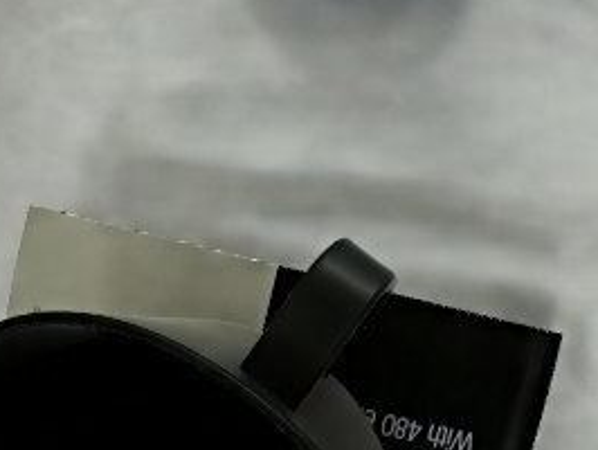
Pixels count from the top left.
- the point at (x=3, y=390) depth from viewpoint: 11.3 cm
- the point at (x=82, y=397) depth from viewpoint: 15.5 cm
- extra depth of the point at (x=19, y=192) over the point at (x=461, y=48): 3.2 cm
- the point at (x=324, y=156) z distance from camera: 19.6 cm
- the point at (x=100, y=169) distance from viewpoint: 22.0 cm
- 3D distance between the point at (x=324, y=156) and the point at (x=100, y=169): 10.6 cm
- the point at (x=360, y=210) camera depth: 19.5 cm
